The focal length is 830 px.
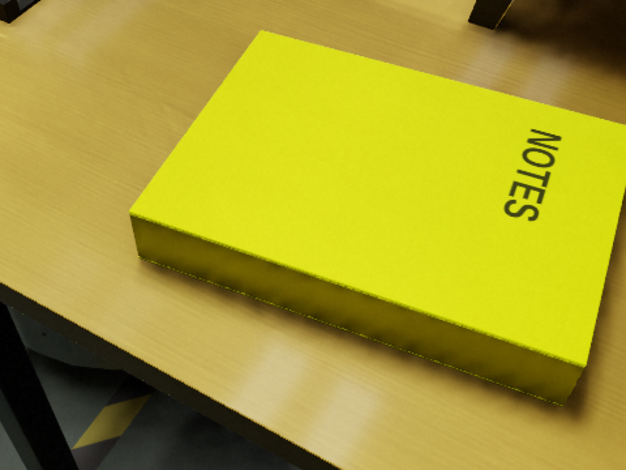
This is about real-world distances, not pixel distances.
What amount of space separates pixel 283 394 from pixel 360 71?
8.32 inches

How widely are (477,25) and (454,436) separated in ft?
1.088

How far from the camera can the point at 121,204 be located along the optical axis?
492mm

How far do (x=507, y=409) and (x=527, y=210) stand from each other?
104mm

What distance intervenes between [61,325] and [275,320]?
0.118 m

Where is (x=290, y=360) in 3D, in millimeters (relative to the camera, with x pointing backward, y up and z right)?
(-426, -65, -12)

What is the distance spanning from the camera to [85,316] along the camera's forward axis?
17.30 inches

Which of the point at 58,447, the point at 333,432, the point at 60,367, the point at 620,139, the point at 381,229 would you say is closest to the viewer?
the point at 333,432

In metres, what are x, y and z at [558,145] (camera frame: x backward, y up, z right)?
(-0.474, 0.051, 0.139)

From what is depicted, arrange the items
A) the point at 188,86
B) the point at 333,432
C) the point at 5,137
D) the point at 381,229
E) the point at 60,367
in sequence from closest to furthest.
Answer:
the point at 333,432, the point at 381,229, the point at 5,137, the point at 188,86, the point at 60,367

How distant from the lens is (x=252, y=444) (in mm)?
1207

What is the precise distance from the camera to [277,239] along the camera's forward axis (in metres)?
0.424

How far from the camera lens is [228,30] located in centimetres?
60.4

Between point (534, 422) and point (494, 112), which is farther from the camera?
point (494, 112)

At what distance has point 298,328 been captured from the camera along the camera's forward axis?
1.440 feet

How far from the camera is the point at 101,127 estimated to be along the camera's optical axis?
21.04 inches

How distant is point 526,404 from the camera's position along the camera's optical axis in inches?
16.31

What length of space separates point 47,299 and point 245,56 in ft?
0.635

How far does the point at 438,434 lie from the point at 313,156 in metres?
0.165

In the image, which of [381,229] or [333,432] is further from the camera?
[381,229]

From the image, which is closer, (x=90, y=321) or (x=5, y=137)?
(x=90, y=321)

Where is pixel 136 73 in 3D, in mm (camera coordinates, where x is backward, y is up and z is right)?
(-570, 112, -123)

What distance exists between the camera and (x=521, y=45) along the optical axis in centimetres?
60.0
